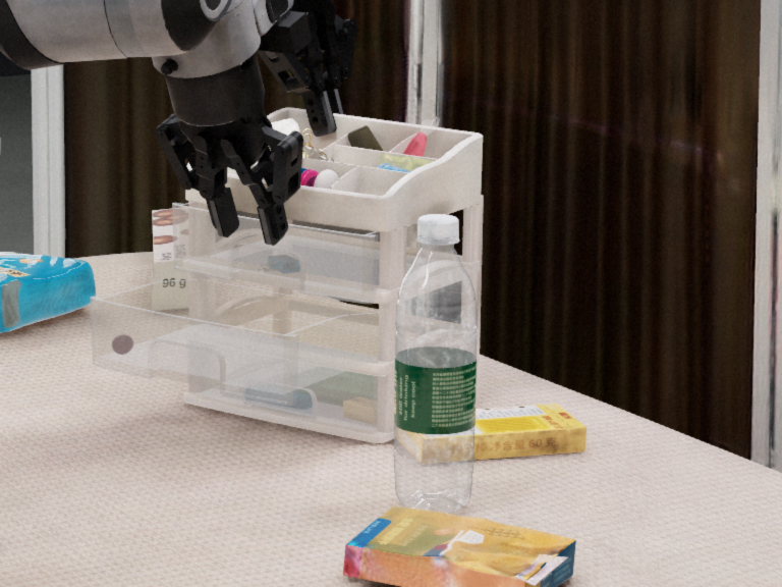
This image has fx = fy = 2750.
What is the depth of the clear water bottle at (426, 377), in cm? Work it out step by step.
True span ≈ 6.3 cm
Edges: (394, 377), (476, 379)
Span in pixels = √((476 − 394)² + (379 − 377)²) = 82 px
Depth = focal length × true span ÷ span in pixels = 2750 × 6.3 ÷ 82 = 211.3 cm
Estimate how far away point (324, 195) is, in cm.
226.9
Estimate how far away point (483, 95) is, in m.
3.053
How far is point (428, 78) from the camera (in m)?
3.093
